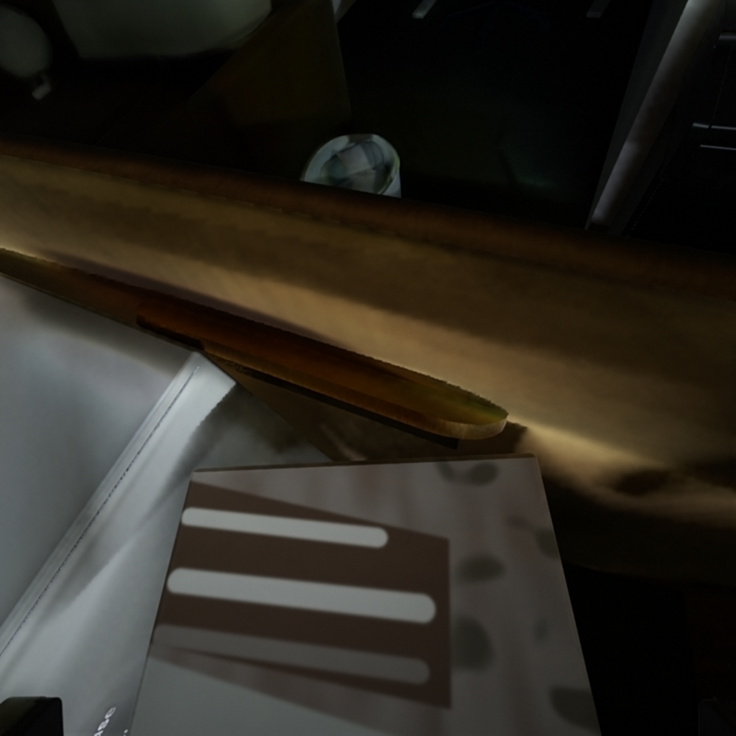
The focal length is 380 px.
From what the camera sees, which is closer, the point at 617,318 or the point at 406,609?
the point at 617,318

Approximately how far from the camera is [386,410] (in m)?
0.069

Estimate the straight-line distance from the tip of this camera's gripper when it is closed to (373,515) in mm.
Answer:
28

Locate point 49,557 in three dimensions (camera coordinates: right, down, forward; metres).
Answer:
(-0.055, 0.033, 0.065)

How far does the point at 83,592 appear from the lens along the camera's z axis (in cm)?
7.3

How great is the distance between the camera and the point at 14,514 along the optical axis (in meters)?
0.070

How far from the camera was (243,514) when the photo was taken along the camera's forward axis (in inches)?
2.84

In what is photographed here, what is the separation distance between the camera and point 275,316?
77mm

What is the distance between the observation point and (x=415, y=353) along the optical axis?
0.066 metres

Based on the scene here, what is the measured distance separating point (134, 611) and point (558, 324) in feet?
0.352

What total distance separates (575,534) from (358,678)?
12.6 centimetres

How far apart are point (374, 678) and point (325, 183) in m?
1.737

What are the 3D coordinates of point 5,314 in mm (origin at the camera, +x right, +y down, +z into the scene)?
(-91, -14, 95)

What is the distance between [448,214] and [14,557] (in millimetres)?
91

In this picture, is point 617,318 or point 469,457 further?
point 469,457

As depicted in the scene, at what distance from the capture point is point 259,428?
11.0 centimetres

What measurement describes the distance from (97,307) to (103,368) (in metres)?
0.065

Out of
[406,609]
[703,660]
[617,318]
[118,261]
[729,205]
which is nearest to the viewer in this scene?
[617,318]

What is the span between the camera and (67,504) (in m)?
0.069

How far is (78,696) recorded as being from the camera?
0.081 m

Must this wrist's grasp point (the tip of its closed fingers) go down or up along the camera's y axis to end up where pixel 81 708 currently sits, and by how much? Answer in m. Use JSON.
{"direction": "down", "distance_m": 0.020}

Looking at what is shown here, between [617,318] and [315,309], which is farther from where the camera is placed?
[315,309]

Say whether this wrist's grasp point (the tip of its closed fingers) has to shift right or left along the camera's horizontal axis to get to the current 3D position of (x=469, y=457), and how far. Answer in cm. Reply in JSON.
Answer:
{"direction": "right", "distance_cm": 1.8}

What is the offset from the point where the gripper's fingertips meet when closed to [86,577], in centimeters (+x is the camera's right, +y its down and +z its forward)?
(-5.5, -1.4, 0.7)

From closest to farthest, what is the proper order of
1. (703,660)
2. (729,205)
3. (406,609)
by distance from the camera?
(406,609)
(703,660)
(729,205)

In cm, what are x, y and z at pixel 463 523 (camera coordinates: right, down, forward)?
(1.7, 2.7, 6.5)

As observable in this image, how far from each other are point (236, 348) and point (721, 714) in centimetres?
9.2
